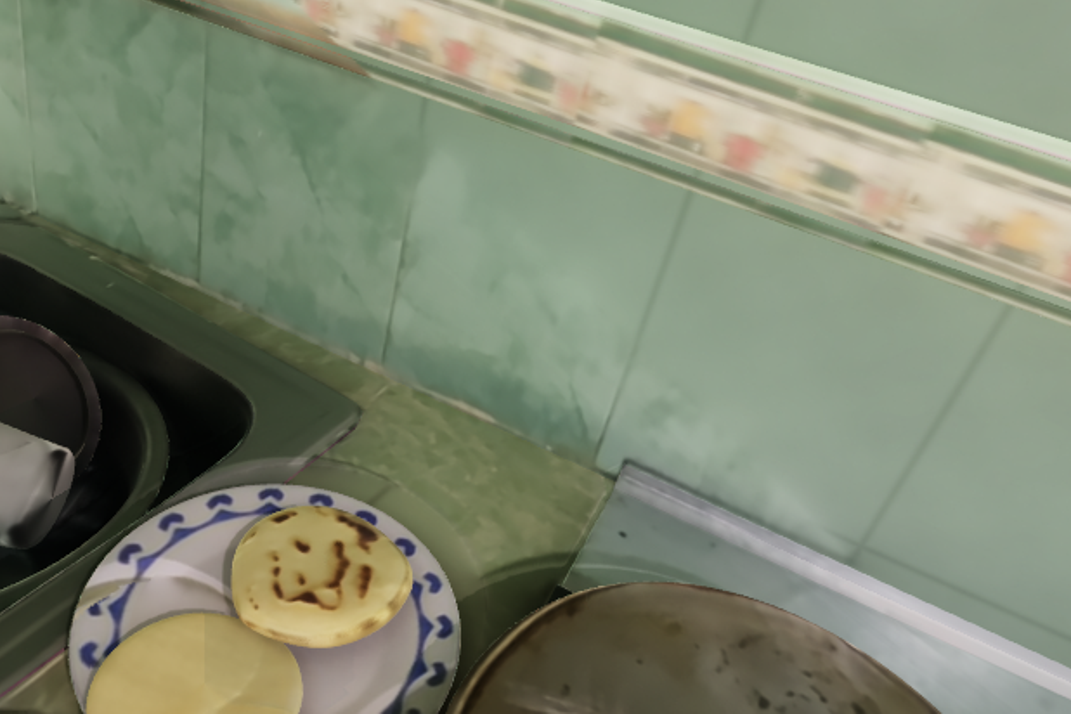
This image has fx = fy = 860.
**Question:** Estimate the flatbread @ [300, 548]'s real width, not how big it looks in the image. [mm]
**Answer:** The flatbread @ [300, 548] has a width of 107 mm.

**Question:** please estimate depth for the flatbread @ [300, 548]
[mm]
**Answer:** Relative to the camera, the flatbread @ [300, 548] sits at a depth of 525 mm.

